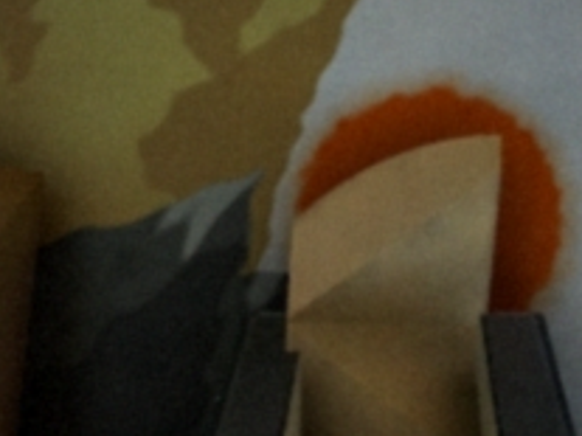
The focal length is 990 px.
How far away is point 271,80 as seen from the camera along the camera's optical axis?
133 mm

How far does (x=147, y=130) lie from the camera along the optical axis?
134mm

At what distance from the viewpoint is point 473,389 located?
11.2cm

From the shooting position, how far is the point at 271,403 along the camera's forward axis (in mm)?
96

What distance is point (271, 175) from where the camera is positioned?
13.1 centimetres

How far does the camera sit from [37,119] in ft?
0.45

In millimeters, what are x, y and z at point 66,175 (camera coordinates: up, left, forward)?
(6, 29, 135)

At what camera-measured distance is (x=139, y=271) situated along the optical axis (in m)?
0.13

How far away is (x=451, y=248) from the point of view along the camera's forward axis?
0.361 ft

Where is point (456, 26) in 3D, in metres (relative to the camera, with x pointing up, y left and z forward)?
(0.026, -0.022, 0.130)

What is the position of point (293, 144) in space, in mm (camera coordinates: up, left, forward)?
(10, 0, 132)

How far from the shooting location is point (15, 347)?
129mm
